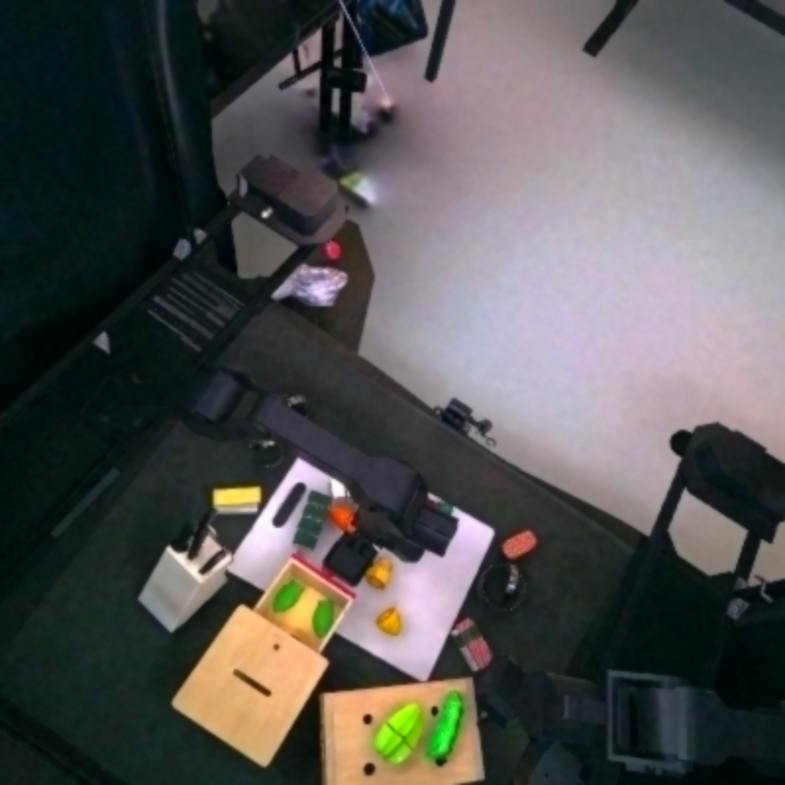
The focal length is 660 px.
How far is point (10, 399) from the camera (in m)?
1.168
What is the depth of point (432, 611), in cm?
107.7
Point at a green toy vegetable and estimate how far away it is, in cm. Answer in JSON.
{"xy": [436, 746], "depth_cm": 85.9}
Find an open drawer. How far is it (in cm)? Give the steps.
Position in the image: (309, 575)
Edge pixels: (274, 581), (339, 623)
Apparent span = √((339 − 274)² + (623 − 581)²) = 77 px
Real span ≈ 11.4 cm
Distance = focal length × real span ÷ apparent span = 660 × 11.4 ÷ 77 = 97.7 cm
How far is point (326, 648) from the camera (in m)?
1.031
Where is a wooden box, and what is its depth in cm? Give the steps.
Position in the image: (242, 660)
Edge pixels: (205, 653), (298, 715)
Apparent span = √((298 − 205)² + (715 − 653)²) = 112 px
Real span ≈ 15.0 cm
Distance = focal length × real span ÷ apparent span = 660 × 15.0 ÷ 112 = 88.4 cm
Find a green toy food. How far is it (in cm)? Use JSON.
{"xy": [409, 727], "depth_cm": 85.2}
